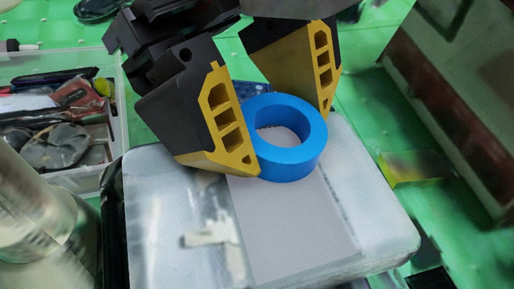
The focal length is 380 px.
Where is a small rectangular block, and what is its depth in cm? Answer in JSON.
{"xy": [403, 162], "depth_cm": 33.5}
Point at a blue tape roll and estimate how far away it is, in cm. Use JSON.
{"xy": [257, 114], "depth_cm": 21.1}
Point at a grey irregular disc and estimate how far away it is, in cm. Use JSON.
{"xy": [55, 152], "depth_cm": 26.8}
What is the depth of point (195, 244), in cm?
17.3
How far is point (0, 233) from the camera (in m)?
0.171
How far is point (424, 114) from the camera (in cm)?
38.7
